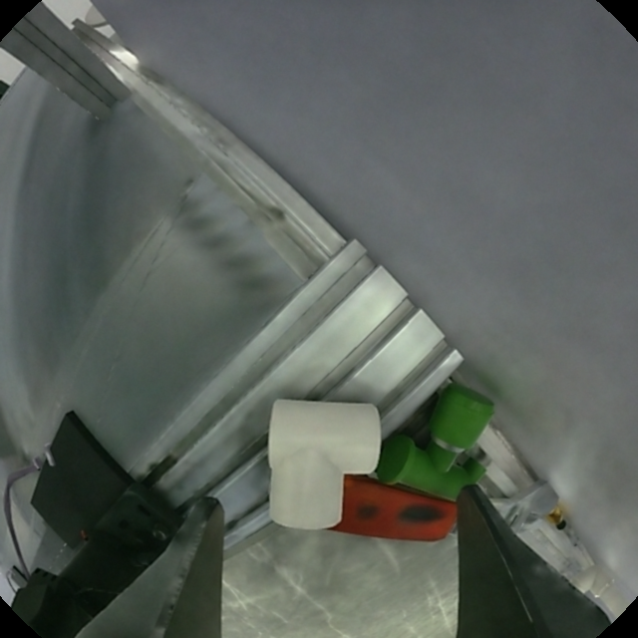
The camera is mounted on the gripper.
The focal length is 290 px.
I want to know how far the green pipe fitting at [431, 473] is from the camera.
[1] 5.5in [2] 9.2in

1

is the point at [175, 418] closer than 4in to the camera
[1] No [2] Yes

1

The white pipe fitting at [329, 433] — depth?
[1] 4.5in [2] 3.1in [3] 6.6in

1

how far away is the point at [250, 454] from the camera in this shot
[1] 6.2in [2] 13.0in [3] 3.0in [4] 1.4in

1

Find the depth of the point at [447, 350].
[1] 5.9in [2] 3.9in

1

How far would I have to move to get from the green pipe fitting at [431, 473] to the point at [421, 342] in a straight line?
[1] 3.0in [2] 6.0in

1

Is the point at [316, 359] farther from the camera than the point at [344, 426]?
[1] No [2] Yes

2

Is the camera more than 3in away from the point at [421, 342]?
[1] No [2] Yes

2

